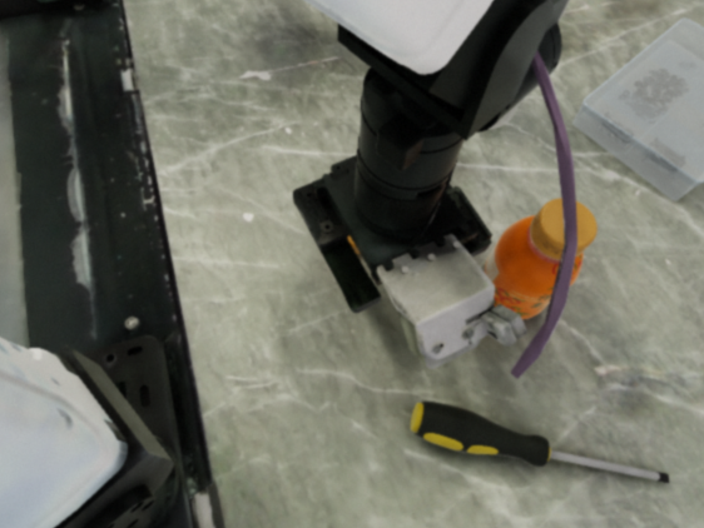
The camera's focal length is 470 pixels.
What is the depth value of the clear plastic case @ (675, 126)?
A. 26.4 cm B. 8.7 cm C. 45.9 cm D. 15.2 cm
C.

What is the depth value of pixel (447, 58)?
A. 30.6 cm B. 14.9 cm
B.

What is the depth value of pixel (307, 212)?
A. 16.4 cm B. 147.4 cm C. 34.1 cm D. 70.9 cm
C.

What is the depth value of pixel (268, 393)?
A. 62.6 cm B. 22.7 cm C. 37.7 cm D. 13.6 cm
C.

What is the depth value of pixel (9, 184)?
A. 44.8 cm B. 22.6 cm
A.

